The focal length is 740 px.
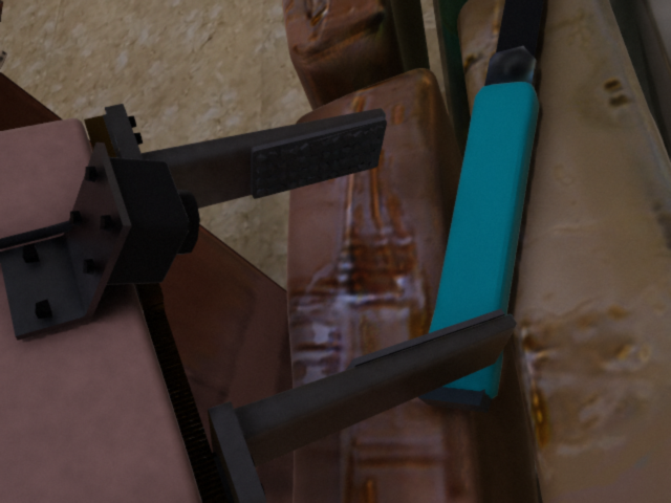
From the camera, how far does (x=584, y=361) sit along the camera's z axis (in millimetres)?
264

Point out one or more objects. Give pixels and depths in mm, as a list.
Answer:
- blue utility knife (479, 262): 279 mm

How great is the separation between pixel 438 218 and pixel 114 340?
0.543 ft

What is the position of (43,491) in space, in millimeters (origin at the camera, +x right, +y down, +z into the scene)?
(-65, 53, 164)

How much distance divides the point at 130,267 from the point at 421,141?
7.26 inches

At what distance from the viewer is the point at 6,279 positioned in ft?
0.63

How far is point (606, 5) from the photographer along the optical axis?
1.060ft

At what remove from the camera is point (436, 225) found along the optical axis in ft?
1.03

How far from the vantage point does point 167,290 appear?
0.72 metres

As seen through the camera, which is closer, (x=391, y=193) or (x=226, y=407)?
(x=226, y=407)

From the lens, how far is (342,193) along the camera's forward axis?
337 millimetres

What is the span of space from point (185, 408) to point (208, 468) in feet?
0.06

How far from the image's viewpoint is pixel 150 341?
0.19m

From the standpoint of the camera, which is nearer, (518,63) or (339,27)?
(518,63)

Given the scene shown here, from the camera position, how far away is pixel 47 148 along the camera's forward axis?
0.22m

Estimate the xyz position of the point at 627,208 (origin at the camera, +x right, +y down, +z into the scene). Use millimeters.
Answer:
(109, -16, 277)

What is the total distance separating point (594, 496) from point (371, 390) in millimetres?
96

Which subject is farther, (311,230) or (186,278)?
(186,278)
